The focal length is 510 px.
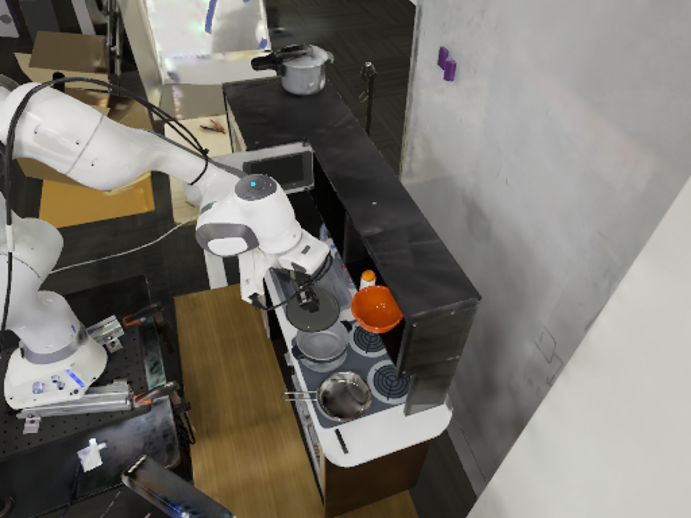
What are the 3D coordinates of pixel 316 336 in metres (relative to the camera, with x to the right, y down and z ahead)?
(-0.073, 0.195, 1.277)

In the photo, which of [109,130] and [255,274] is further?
[255,274]

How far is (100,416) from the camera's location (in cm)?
119.0

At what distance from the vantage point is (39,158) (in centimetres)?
74.4

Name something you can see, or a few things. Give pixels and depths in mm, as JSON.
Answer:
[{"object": "pressure cooker", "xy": [313, 81], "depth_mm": 1348}, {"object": "silver frying pan", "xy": [346, 386], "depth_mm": 1185}]

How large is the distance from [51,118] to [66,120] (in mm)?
18

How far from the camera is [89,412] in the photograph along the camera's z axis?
1.189 meters

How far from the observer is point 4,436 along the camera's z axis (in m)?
1.152

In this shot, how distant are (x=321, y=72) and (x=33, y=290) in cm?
86.0

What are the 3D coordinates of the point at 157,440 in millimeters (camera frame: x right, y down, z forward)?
(-433, 418, 1171)

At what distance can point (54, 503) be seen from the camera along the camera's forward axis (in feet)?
3.522

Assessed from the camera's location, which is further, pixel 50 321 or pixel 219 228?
pixel 50 321

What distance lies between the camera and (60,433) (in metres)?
1.159

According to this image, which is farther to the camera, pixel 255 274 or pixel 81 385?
pixel 81 385

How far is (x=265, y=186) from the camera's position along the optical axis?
853mm

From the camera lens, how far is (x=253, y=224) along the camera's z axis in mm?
872

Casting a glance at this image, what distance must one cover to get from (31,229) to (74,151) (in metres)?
0.312

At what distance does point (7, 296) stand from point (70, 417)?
1.641 feet
